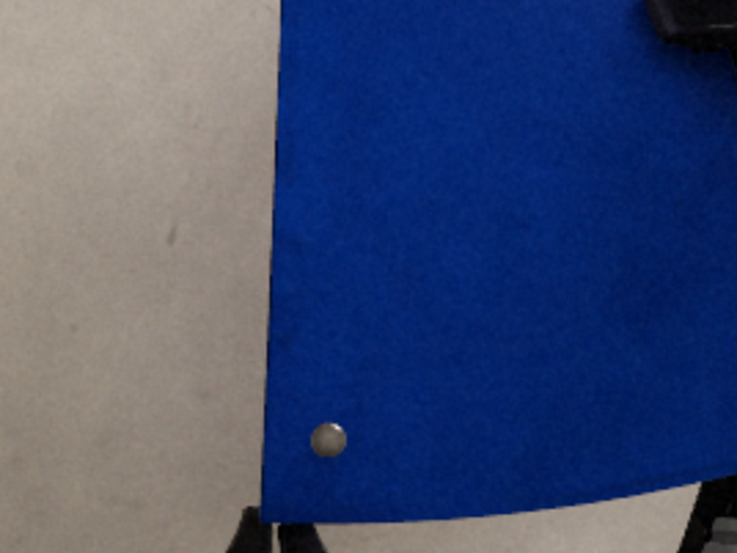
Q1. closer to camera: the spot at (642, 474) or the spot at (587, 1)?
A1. the spot at (642, 474)

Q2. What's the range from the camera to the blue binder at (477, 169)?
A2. 148 mm

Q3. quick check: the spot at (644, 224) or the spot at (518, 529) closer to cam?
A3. the spot at (644, 224)

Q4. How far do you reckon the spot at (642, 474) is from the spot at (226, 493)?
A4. 124 mm

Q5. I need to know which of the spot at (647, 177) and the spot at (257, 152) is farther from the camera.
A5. the spot at (257, 152)

